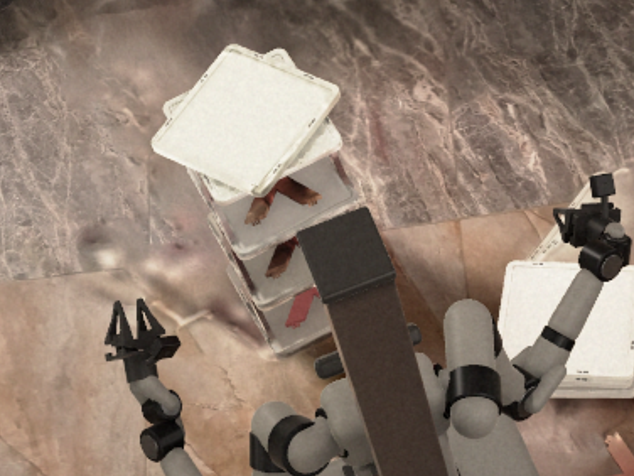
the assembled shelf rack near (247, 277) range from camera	14 feet.
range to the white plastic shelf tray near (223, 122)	13 feet.
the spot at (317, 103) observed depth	13 feet.
